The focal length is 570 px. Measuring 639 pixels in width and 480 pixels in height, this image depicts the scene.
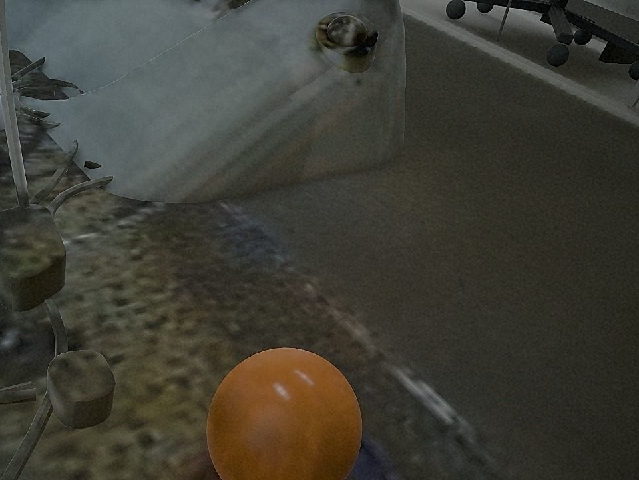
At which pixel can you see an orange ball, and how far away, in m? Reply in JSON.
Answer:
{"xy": [264, 403], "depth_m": 0.258}

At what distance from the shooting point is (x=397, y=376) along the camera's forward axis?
39.8 centimetres

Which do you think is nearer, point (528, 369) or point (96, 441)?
point (96, 441)

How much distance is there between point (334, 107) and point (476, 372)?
28.3 centimetres

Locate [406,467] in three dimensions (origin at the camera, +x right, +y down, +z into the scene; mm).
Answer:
(51, 134, 337)

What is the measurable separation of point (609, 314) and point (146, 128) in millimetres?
466

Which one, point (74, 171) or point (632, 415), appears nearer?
point (632, 415)

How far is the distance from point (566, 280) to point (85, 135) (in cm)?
48.6

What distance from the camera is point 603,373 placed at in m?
0.467

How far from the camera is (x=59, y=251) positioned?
360 millimetres

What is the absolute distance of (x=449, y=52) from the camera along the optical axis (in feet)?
4.276

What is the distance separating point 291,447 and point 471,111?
828 millimetres

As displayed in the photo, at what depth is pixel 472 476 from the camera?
345 millimetres

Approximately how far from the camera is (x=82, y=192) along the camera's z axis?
1.549ft

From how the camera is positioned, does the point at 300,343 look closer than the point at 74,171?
Yes

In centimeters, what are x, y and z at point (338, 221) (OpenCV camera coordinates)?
(1.8, -1.8, 54.9)

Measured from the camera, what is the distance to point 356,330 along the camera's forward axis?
1.396ft

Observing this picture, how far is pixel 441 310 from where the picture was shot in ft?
1.562
